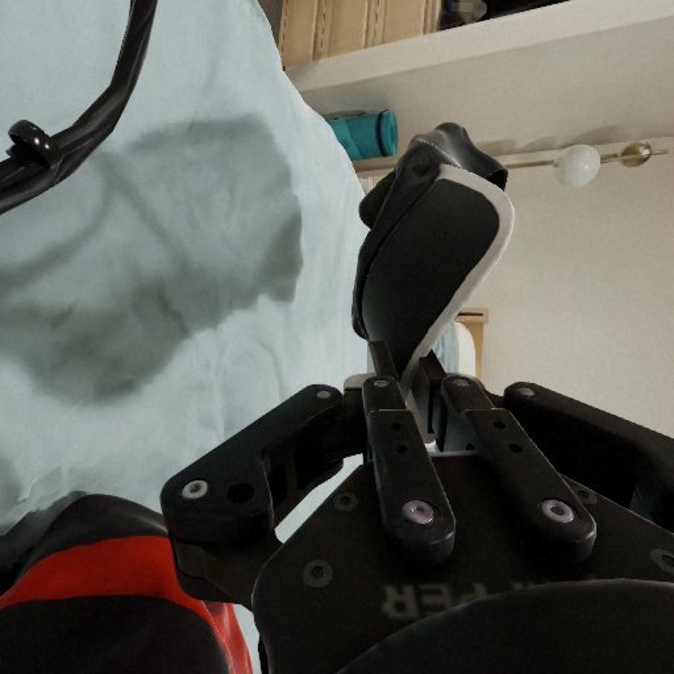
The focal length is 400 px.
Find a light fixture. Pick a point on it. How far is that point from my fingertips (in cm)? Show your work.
Where the fingertips would meet: at (396, 362), depth ≈ 17.2 cm
Light fixture: at (574, 166), depth ≈ 152.2 cm
Ahead = object depth - fingertip depth = 152.2 - 17.2 = 135.0 cm
Right of the fingertips ≈ 88.9 cm
Down from the fingertips ≈ -66.7 cm
Total distance = √(ahead² + right² + down²) = √(135.0² + 88.9² + (-66.7)²) = 174.9 cm
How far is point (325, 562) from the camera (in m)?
0.070
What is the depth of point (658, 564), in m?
0.068
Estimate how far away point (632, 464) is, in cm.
9.6
